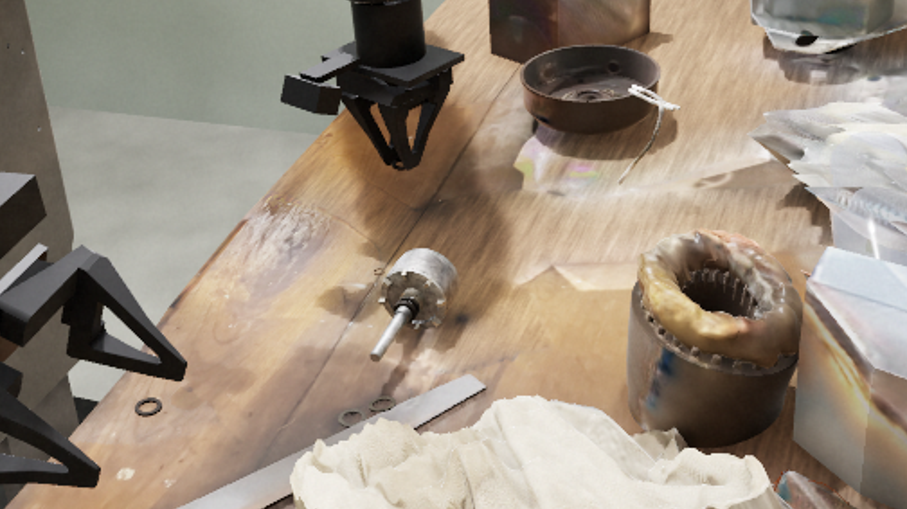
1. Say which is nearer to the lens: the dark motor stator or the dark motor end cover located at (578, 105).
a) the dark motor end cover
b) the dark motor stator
b) the dark motor stator
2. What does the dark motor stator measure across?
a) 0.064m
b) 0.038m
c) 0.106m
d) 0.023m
c) 0.106m
